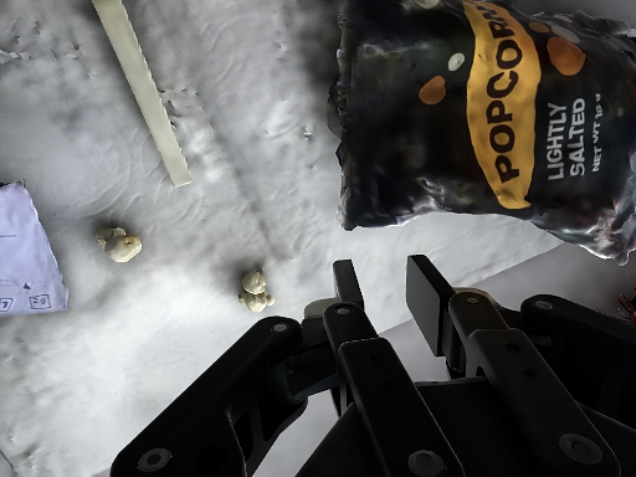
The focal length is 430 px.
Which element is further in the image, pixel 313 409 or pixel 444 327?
pixel 313 409

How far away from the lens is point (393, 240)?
0.244m

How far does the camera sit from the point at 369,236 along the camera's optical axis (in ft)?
0.778

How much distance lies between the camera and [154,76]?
20.6 cm

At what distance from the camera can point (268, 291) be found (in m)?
0.239

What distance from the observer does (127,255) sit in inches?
8.22

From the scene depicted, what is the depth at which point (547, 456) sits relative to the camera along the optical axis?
6.9cm

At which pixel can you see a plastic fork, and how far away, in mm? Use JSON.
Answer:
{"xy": [160, 133], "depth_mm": 209}

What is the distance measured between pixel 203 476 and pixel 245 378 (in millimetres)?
26

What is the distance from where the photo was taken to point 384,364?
0.299 feet

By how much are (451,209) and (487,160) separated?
26mm

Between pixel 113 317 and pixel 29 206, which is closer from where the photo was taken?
pixel 29 206

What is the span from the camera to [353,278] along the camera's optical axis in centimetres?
14.7

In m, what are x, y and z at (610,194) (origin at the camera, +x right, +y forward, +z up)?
(0.132, 0.195, 0.020)

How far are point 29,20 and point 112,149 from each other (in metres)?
0.063

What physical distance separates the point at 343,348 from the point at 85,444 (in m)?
0.219

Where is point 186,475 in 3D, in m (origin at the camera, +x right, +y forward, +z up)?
(-0.022, 0.073, -0.040)

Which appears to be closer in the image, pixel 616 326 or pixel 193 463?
pixel 193 463
